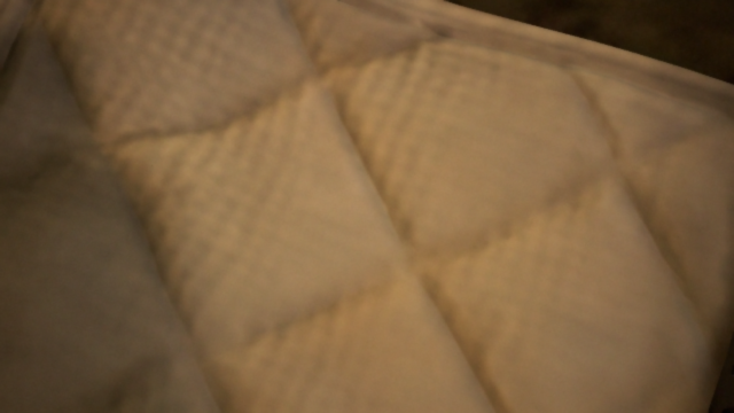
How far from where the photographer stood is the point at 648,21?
0.507m

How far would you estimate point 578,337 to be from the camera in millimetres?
450

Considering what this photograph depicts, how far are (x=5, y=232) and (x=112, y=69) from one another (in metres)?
0.046

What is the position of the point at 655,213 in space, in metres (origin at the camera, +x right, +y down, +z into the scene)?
(0.060, 0.002, 0.465)

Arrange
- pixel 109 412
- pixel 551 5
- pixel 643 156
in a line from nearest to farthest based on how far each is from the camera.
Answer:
pixel 109 412
pixel 643 156
pixel 551 5

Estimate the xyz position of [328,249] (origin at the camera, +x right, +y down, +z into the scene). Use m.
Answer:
(-0.008, 0.009, 0.460)

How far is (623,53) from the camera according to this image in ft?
1.597

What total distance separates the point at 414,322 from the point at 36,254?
0.077 meters

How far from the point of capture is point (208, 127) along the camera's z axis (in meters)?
0.476

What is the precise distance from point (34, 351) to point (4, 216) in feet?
0.097

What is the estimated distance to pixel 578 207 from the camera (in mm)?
466

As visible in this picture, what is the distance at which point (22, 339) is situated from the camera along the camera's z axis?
1.463 ft

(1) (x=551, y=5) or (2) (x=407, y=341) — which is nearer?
(2) (x=407, y=341)

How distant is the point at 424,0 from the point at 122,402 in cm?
11.6

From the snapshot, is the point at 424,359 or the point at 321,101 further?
the point at 321,101

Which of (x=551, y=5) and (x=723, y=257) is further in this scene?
(x=551, y=5)

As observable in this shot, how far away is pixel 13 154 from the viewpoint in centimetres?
46.8

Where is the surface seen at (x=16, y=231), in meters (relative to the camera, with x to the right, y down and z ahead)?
(-0.071, 0.005, 0.453)

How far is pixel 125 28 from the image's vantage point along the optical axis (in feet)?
1.572

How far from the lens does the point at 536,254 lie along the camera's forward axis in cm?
46.1

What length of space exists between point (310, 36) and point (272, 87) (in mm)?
16

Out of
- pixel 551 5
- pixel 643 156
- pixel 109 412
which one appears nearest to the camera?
pixel 109 412

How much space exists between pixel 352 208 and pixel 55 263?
6.2cm
